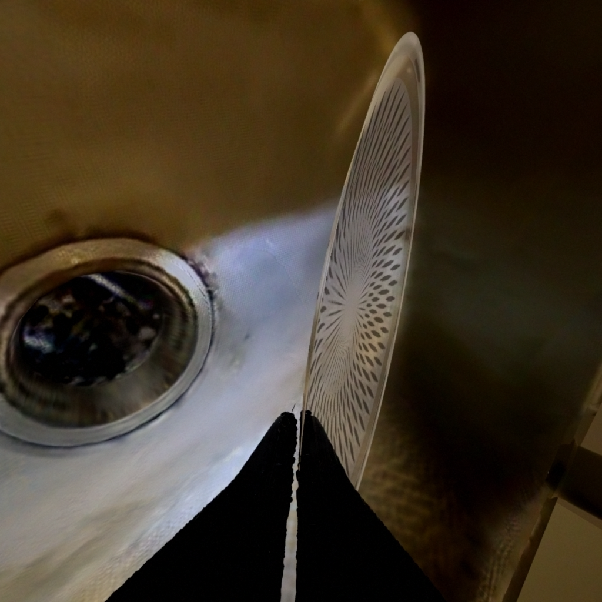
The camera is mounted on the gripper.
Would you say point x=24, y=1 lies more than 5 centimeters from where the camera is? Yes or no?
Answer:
yes
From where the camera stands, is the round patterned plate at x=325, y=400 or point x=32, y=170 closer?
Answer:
point x=32, y=170
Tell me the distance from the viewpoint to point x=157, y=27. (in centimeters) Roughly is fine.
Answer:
14 centimeters
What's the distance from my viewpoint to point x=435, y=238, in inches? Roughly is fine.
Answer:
12 inches
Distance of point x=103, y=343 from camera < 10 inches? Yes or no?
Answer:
yes
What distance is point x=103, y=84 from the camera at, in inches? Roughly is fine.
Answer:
5 inches
